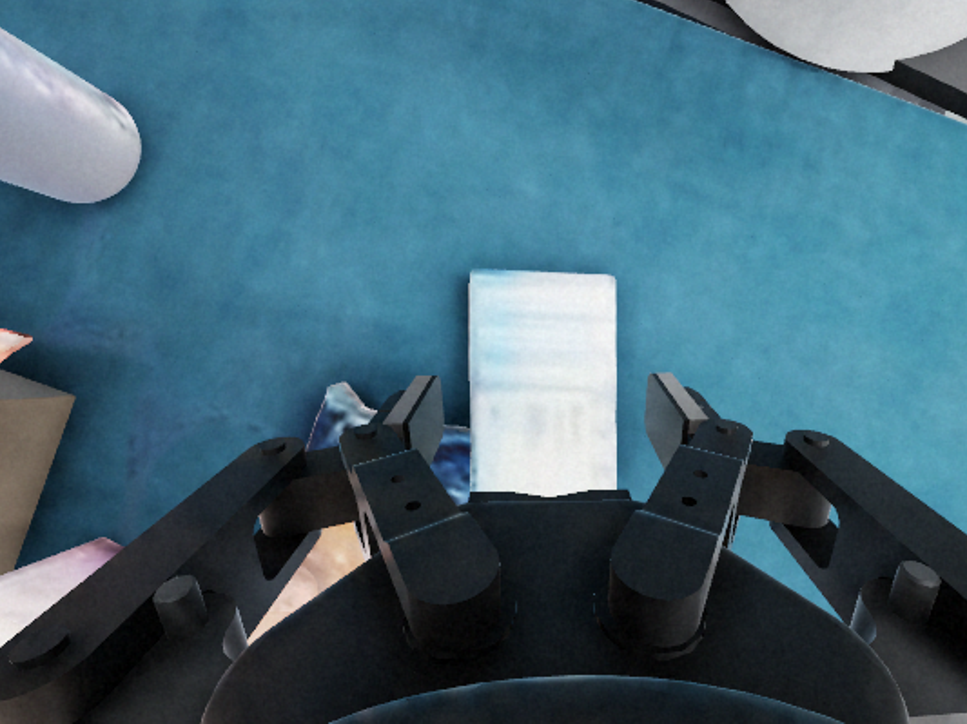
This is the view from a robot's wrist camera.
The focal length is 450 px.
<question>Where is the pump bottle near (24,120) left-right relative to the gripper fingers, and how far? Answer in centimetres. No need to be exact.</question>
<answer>Left 16 centimetres</answer>
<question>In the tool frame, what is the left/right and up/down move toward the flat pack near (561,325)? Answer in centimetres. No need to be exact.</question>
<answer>Right 1 centimetre / up 2 centimetres</answer>
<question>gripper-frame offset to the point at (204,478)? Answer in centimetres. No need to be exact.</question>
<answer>Left 14 centimetres / down 4 centimetres / forward 2 centimetres</answer>
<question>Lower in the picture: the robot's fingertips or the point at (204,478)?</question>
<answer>The point at (204,478)</answer>
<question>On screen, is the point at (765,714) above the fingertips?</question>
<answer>No</answer>
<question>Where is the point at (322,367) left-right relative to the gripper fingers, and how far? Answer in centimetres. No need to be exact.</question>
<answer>Left 9 centimetres</answer>
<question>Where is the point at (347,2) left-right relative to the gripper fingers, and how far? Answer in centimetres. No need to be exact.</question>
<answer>Left 8 centimetres</answer>
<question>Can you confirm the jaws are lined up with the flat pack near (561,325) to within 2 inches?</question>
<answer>Yes</answer>
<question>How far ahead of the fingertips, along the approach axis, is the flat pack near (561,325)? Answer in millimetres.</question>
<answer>Approx. 22 millimetres</answer>
